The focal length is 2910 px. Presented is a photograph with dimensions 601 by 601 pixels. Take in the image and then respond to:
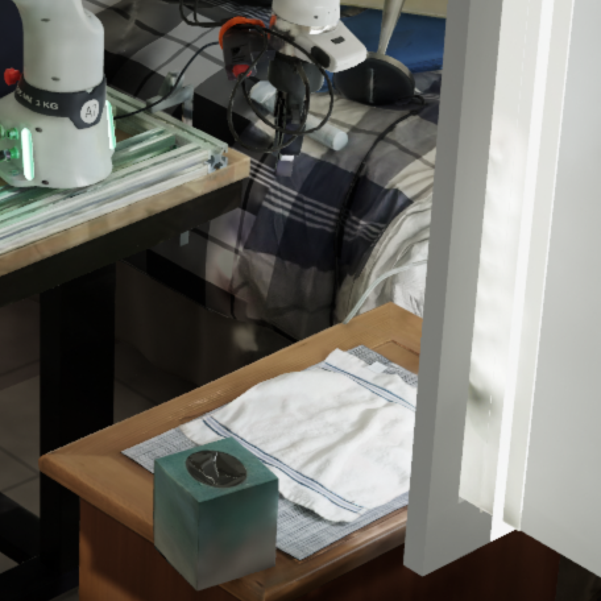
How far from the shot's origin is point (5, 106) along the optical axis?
13.470 feet

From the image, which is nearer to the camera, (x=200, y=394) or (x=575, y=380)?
(x=575, y=380)

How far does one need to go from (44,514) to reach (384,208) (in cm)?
69.6

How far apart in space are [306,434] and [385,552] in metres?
0.209

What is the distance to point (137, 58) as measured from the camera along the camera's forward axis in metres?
4.824

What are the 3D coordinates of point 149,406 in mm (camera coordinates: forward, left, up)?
(5061, 263, -185)

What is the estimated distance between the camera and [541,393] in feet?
10.932

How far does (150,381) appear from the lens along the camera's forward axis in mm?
5137

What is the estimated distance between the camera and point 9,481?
15.837 feet

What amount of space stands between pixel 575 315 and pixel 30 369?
2.060 m

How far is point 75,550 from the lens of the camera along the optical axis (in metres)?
4.376

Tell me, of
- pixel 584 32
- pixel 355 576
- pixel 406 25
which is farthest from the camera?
pixel 406 25

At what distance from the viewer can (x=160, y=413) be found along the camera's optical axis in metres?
3.837

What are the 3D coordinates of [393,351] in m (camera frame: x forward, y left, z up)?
(4.015, -0.128, -0.070)

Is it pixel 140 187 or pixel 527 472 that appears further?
pixel 140 187

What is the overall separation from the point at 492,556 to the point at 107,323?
71.8 centimetres

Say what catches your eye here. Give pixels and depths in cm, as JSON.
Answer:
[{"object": "tissue box", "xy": [220, 477], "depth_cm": 347.7}, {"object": "grey woven placemat", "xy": [298, 530], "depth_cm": 360.2}]

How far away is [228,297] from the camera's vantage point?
15.381 ft
